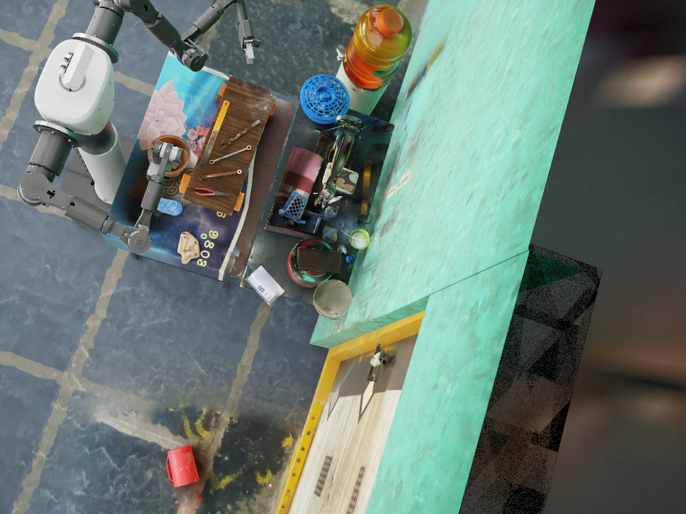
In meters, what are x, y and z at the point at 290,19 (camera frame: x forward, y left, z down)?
(4.457, 0.303, -1.369)

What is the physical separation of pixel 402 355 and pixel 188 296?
166.7 centimetres

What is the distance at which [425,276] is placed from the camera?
2.272 m

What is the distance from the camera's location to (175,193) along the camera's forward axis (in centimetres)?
336.3

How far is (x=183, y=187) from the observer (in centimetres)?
327.2

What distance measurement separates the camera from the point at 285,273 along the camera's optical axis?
339.5cm

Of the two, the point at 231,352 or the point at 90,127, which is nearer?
the point at 90,127

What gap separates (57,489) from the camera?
3.799 meters

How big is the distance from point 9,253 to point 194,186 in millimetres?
1322

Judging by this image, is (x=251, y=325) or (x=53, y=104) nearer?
(x=53, y=104)

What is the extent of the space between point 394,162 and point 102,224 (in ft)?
4.695

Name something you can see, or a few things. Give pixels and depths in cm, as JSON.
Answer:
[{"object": "brown wooden board", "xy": [242, 106], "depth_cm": 334.9}, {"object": "round shallow container", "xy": [338, 301], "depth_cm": 341.1}, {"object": "blue basket cover", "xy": [329, 88], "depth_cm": 342.9}, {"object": "orange water jug", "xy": [366, 64], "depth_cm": 367.9}, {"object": "dark brown rectangular slab", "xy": [311, 260], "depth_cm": 313.9}, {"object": "pink folded cloth", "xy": [297, 174], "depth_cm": 343.6}]

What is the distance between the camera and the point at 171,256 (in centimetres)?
332.7

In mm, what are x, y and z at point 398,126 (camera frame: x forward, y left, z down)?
(3856, -279, -653)

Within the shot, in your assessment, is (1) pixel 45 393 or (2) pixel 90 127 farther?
(1) pixel 45 393

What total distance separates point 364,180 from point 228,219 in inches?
25.42

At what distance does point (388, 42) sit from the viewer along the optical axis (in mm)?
3518

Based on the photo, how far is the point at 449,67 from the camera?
3102 millimetres
